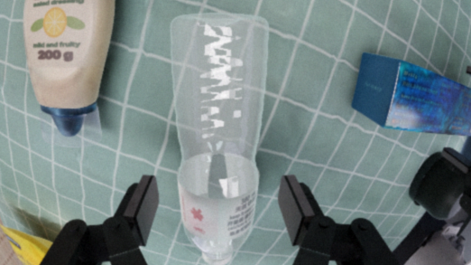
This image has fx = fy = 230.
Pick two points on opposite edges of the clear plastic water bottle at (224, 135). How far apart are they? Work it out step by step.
Physical size ≈ 5.0 cm
Edge pixels: (177, 135), (259, 135)
Size in the image = 259 - 177 = 82 px
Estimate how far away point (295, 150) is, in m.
0.19
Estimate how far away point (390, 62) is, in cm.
12.5
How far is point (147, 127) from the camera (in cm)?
18.2
